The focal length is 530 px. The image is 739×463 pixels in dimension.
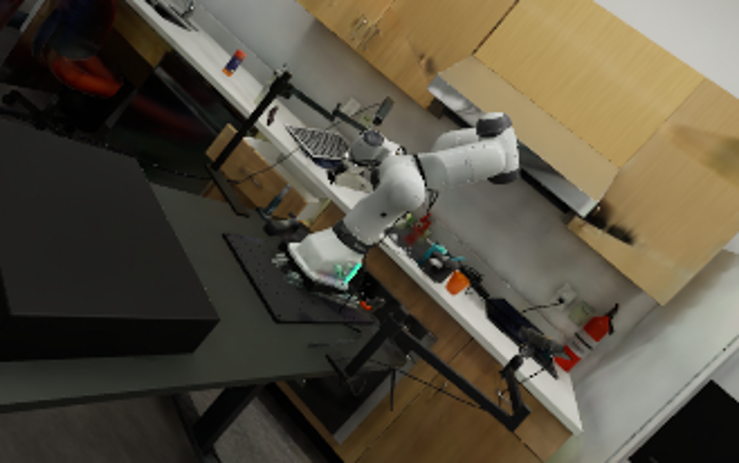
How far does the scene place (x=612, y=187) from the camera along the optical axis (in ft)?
6.925

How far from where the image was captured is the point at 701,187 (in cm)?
202.3

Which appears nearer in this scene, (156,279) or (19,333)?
(19,333)

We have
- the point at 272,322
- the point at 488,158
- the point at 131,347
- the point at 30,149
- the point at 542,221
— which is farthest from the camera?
the point at 542,221

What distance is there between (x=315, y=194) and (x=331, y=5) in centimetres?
90.2

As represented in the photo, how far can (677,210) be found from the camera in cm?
205.5

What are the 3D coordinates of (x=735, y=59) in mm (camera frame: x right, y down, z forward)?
(1578, -754, 2239)

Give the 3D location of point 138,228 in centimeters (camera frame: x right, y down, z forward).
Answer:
(-44.0, -1.3, 99.7)

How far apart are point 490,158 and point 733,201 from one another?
115.0 cm

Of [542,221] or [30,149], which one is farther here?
[542,221]

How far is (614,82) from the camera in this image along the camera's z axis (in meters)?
2.066

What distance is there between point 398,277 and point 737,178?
4.295ft

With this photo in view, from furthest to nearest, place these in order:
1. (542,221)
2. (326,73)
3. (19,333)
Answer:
(326,73) → (542,221) → (19,333)

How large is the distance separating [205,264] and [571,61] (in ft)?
5.476

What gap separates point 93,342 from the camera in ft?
2.638

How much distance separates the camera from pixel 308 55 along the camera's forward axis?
110.10 inches

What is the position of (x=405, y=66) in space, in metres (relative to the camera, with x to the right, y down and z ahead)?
(0.161, -0.754, 2.297)

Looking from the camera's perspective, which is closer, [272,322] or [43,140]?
[43,140]

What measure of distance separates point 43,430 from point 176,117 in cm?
131.8

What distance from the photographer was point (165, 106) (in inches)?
92.54

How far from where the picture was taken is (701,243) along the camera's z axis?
204.5 centimetres

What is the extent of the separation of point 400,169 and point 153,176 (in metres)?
1.456

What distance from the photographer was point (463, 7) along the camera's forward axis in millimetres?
2199
